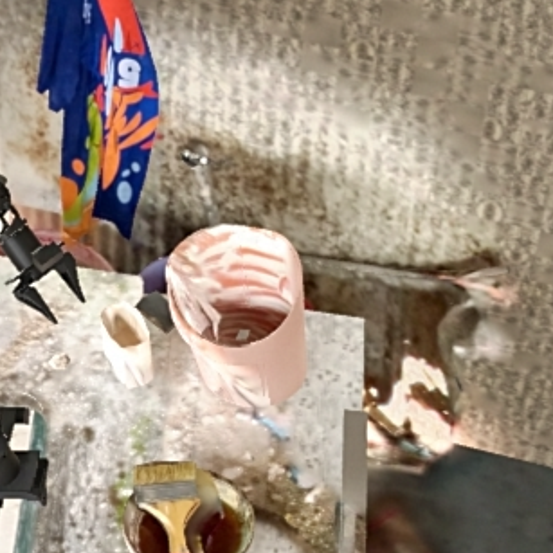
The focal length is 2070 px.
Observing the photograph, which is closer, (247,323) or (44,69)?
(247,323)

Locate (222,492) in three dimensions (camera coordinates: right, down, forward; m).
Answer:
(-0.083, 0.332, 3.185)

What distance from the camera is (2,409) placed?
9.667 ft

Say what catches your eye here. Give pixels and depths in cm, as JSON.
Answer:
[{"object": "paintbrush", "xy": [173, 507], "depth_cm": 311.4}]

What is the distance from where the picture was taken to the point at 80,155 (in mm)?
3888

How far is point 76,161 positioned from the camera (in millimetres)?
3900

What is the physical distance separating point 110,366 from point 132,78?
2.116ft

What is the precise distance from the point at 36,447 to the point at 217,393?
0.306 meters

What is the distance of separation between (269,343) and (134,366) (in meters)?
0.263

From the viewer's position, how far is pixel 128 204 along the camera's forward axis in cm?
395.1

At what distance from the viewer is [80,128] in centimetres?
384.0

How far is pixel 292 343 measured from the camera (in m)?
3.253

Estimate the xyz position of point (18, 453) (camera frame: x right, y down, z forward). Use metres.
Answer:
(-0.363, 0.249, 2.911)

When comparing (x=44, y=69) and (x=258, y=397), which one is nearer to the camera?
(x=258, y=397)

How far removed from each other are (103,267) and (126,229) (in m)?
0.122

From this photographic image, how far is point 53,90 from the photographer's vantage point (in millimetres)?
3784

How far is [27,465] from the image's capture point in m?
2.896
